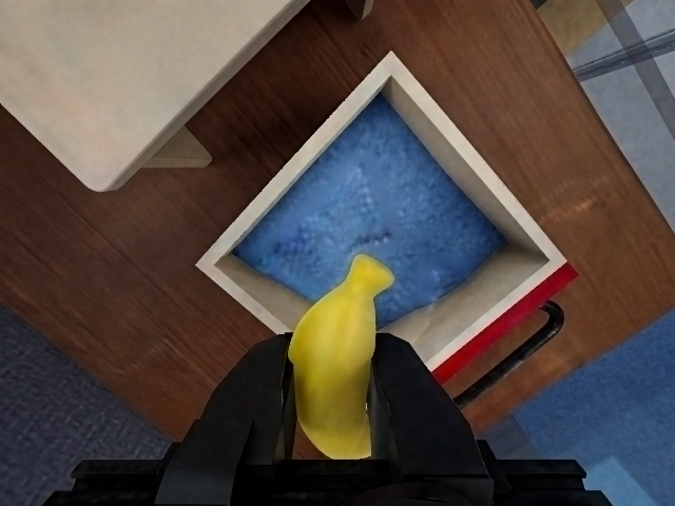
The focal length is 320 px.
1. From fingertips to the open drawer near (458,322), what's the distance? Write numbers in words.
eight centimetres
